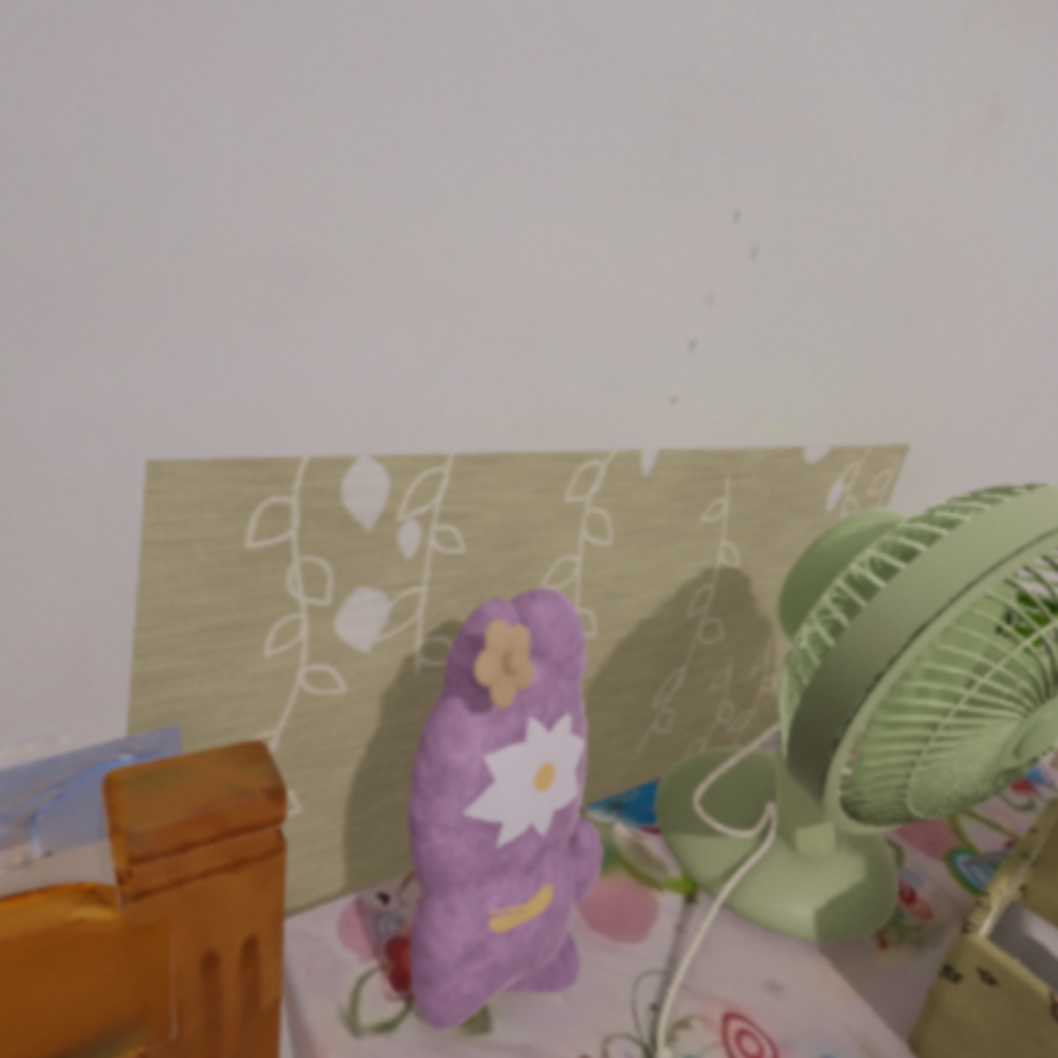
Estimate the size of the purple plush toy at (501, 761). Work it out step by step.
Actual size ≈ 21.7 cm
Endpoints: (499, 598), (506, 991)
Size in pixels = √((506 - 499)² + (991 - 598)²) = 393 px
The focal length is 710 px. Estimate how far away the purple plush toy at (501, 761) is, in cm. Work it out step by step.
Depth = focal length × actual size / size in pixels = 710 × 21.7 / 393 = 39.2 cm
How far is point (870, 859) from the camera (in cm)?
52.2
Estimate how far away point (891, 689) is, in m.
0.342
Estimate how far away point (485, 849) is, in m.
0.365
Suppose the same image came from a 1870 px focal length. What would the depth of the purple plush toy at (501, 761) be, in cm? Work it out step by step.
Depth = focal length × actual size / size in pixels = 1870 × 21.7 / 393 = 103.3 cm
